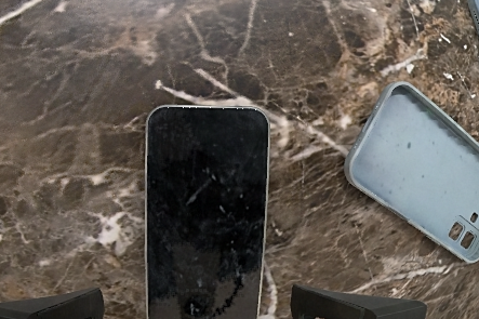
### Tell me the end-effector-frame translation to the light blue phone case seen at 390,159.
right by 125 millimeters, up by 62 millimeters, forward by 49 millimeters

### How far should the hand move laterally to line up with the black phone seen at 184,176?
left by 7 millimeters

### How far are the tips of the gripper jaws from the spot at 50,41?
~176 millimeters

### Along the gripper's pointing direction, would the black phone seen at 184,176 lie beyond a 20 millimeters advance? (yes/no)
yes

